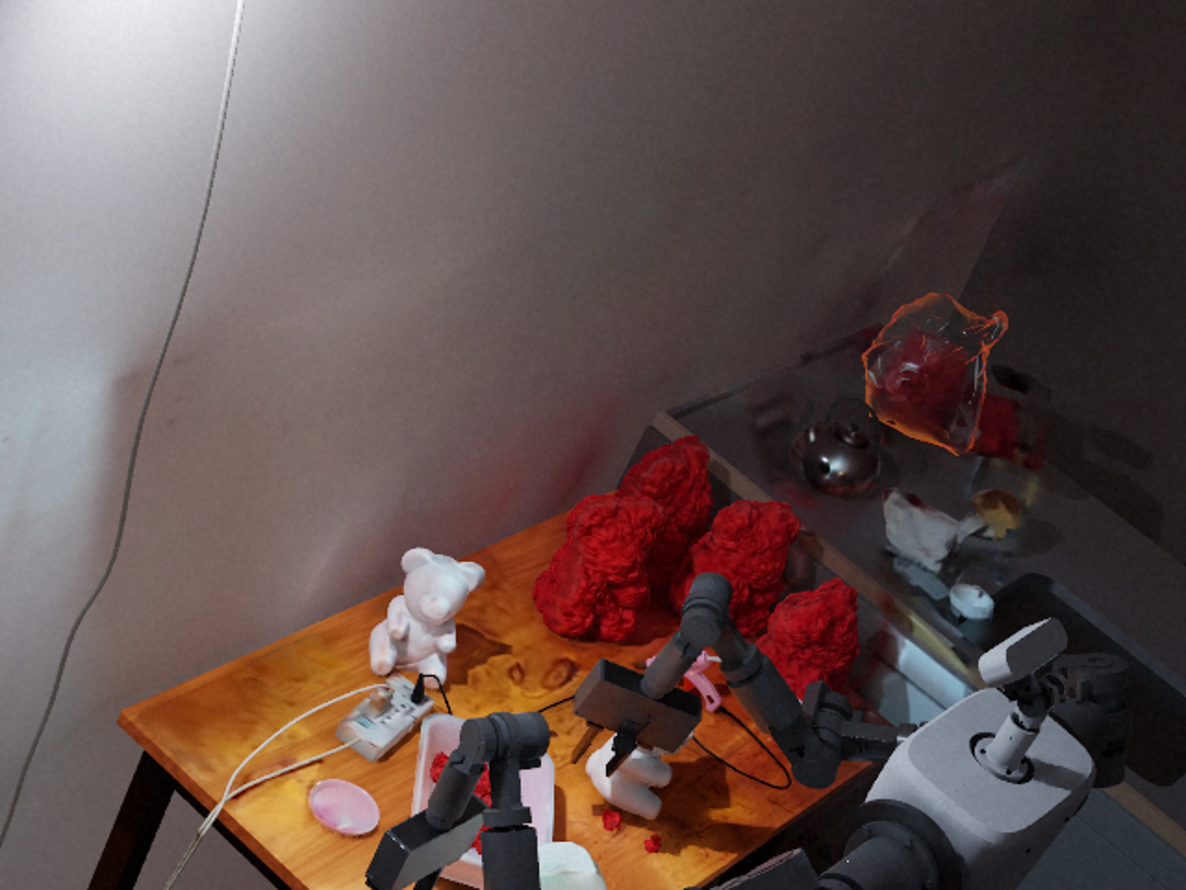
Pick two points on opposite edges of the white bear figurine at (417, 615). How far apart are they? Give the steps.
Physical size ≈ 10.8 cm
Endpoints: (389, 604), (455, 630)
Size in the image = √((455 - 389)² + (630 - 604)²) = 71 px
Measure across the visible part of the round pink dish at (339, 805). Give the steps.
Physical size ≈ 10.7 cm
Endpoints: (309, 790), (377, 824)
Size in the image = √((377 - 309)² + (824 - 790)²) = 76 px
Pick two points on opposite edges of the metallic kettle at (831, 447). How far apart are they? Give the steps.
Physical size ≈ 15.3 cm
Endpoints: (791, 446), (876, 450)
Size in the image = √((876 - 791)² + (450 - 446)²) = 85 px
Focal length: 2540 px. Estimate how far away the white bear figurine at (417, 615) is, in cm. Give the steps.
Depth = focal length · physical size / size in the image = 2540 · 10.8 / 71 = 386.4 cm
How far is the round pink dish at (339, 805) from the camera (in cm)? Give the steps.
Depth = focal length · physical size / size in the image = 2540 · 10.7 / 76 = 357.6 cm
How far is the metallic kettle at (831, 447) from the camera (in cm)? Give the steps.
Depth = focal length · physical size / size in the image = 2540 · 15.3 / 85 = 457.2 cm
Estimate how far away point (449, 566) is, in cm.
380.1
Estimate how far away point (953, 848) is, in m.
3.085
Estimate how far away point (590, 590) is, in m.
4.055
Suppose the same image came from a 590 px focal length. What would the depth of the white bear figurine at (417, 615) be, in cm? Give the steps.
Depth = focal length · physical size / size in the image = 590 · 10.8 / 71 = 89.7 cm
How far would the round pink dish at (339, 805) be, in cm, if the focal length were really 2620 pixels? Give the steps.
Depth = focal length · physical size / size in the image = 2620 · 10.7 / 76 = 368.9 cm
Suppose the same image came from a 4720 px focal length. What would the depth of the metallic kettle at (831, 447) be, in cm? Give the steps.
Depth = focal length · physical size / size in the image = 4720 · 15.3 / 85 = 849.6 cm
